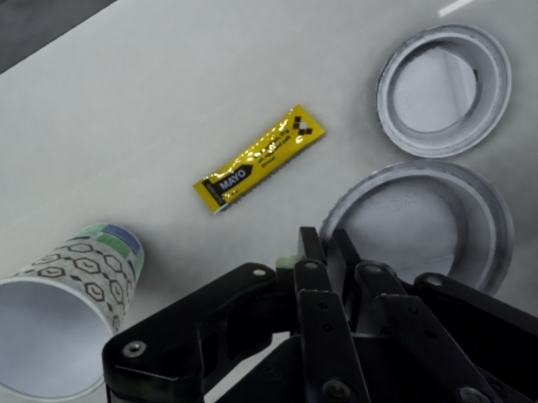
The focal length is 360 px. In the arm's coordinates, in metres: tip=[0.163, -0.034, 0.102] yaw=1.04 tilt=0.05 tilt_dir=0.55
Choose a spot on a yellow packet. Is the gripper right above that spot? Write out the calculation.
Yellow packet: pixel (301, 124)
Going straight down, the gripper lands at: (291, 173)
Offset right in the image ≈ 0.003 m
Offset up in the image ≈ 0.041 m
Image right, in the arm's axes = (cos(yaw), sin(yaw)) = (cos(1.04), sin(1.04)) = (0.506, 0.862)
Image up, in the arm's axes = (-sin(yaw), cos(yaw)) = (-0.862, 0.506)
Move = offset right × image right + offset up × image up = 0.003 × (0.506, 0.862) + 0.041 × (-0.862, 0.506) = (-0.034, 0.023) m
New position = tip + move = (0.163, -0.034) + (-0.034, 0.023) = (0.129, -0.011) m
Length of the move = √((-0.034)² + 0.023²) = 0.041 m
Lined up (within 0.02 m)? 0.041 ≥ 0.02, so no
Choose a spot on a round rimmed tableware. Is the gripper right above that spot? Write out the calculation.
Round rimmed tableware: pixel (416, 108)
Going straight down, the gripper lands at: (291, 173)
Offset right in the image ≈ 0.089 m
Offset up in the image ≈ 0.058 m
Image right, in the arm's axes = (cos(yaw), sin(yaw)) = (cos(1.04), sin(1.04)) = (0.506, 0.862)
Image up, in the arm's axes = (-sin(yaw), cos(yaw)) = (-0.862, 0.506)
Move = offset right × image right + offset up × image up = 0.089 × (0.506, 0.862) + 0.058 × (-0.862, 0.506) = (-0.005, 0.106) m
New position = tip + move = (0.163, -0.034) + (-0.005, 0.106) = (0.158, 0.072) m
Length of the move = √((-0.005)² + 0.106²) = 0.106 m
Lined up (within 0.02 m)? 0.106 ≥ 0.02, so no
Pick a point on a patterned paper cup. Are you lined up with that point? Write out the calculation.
Patterned paper cup: pixel (26, 356)
Going straight down, the gripper lands at: (291, 173)
Offset right in the image ≈ -0.179 m
Offset up in the image ≈ -0.111 m
Image right, in the arm's axes = (cos(yaw), sin(yaw)) = (cos(1.04), sin(1.04)) = (0.506, 0.862)
Image up, in the arm's axes = (-sin(yaw), cos(yaw)) = (-0.862, 0.506)
Move = offset right × image right + offset up × image up = -0.179 × (0.506, 0.862) + (-0.111) × (-0.862, 0.506) = (0.005, -0.210) m
New position = tip + move = (0.163, -0.034) + (0.005, -0.210) = (0.168, -0.244) m
Length of the move = √(0.005² + (-0.210)²) = 0.210 m
Lined up (within 0.02 m)? 0.210 ≥ 0.02, so no
